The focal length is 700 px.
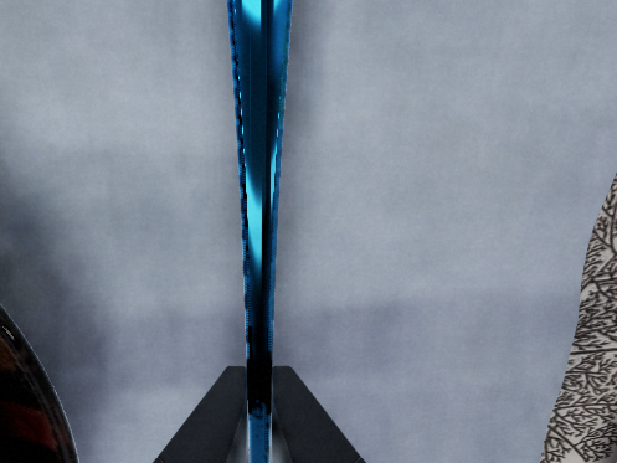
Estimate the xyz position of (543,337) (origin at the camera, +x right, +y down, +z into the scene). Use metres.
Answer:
(0.058, 0.026, 0.178)

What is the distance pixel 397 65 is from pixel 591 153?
48 mm

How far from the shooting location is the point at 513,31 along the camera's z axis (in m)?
0.132

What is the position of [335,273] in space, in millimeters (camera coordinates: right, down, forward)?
(6, 9, 156)

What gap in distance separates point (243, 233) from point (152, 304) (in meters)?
0.042

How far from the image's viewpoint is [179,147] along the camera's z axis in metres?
0.133

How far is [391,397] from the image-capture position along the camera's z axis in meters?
0.182

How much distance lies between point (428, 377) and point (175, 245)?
0.249 ft

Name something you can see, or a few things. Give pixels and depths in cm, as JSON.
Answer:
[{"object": "blue fork", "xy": [258, 57], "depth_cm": 10.4}]

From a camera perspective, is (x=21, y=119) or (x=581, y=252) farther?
(x=581, y=252)

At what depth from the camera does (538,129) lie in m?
0.145

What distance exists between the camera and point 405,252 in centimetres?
15.6

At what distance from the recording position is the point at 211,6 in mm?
120

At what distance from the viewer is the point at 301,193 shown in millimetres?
143

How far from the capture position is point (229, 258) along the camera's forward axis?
0.149 metres

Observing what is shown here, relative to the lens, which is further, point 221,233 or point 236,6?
point 221,233

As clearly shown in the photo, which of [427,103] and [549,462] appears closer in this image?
[427,103]

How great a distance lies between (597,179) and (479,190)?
0.085 feet
